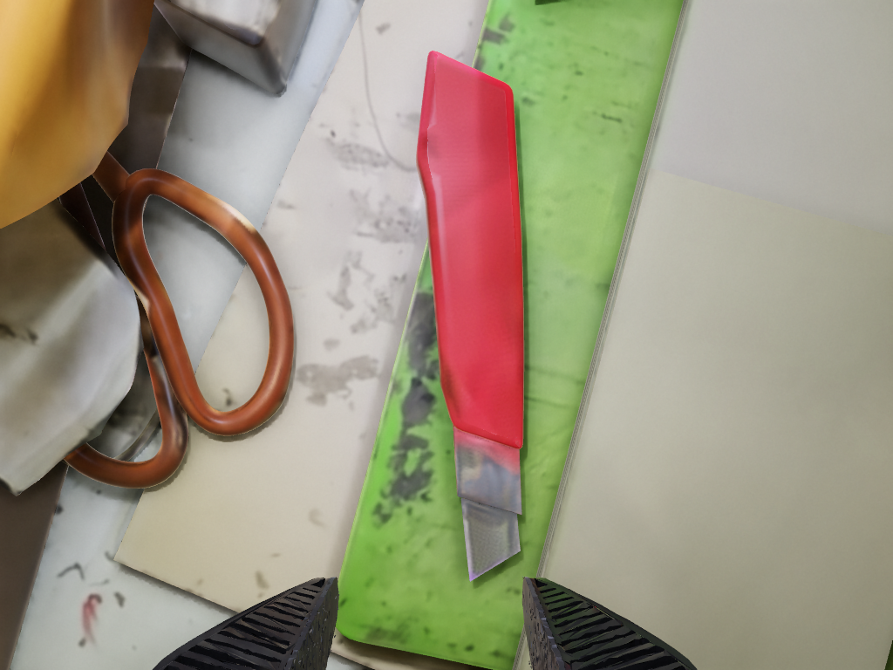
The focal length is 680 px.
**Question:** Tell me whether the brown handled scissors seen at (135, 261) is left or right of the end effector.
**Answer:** Left.

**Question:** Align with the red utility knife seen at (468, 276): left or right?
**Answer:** Right.

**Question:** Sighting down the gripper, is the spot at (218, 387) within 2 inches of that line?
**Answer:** Nope.

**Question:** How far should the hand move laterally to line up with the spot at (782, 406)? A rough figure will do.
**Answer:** 5 inches right.

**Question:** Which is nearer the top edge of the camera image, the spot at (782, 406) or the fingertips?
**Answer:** The spot at (782, 406).

